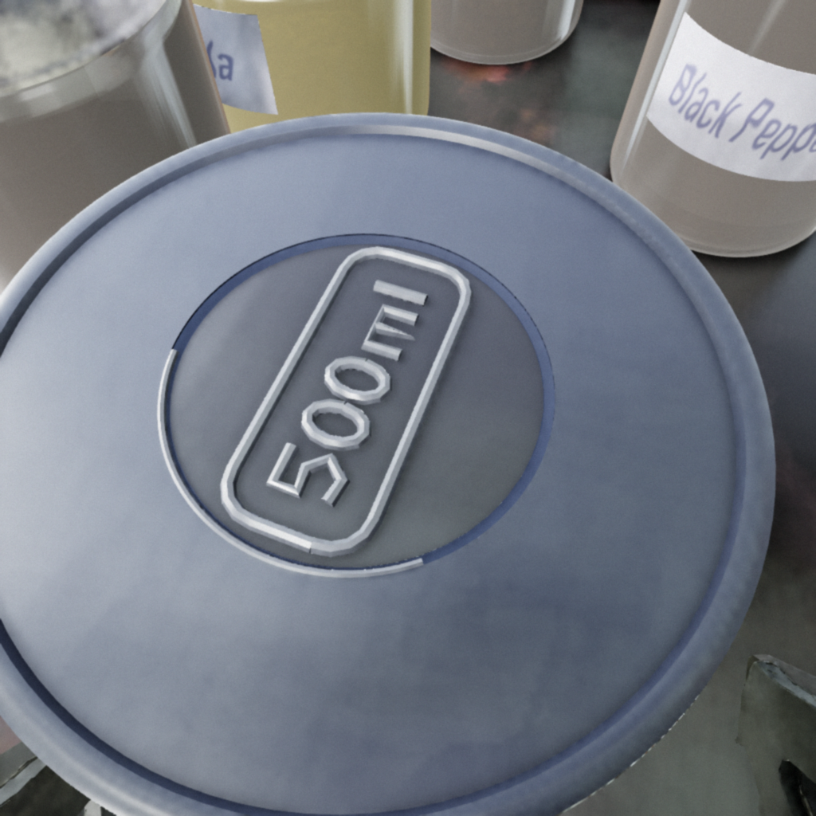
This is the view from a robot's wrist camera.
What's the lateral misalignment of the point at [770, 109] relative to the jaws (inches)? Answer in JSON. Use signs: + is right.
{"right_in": 3.6}
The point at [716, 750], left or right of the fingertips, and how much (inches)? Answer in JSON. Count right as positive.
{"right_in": 2.6}
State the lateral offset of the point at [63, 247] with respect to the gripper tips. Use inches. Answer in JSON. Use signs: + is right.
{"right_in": -1.8}
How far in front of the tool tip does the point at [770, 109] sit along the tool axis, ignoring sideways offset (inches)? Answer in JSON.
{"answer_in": 4.2}
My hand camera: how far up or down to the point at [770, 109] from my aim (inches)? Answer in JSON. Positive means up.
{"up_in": 3.6}
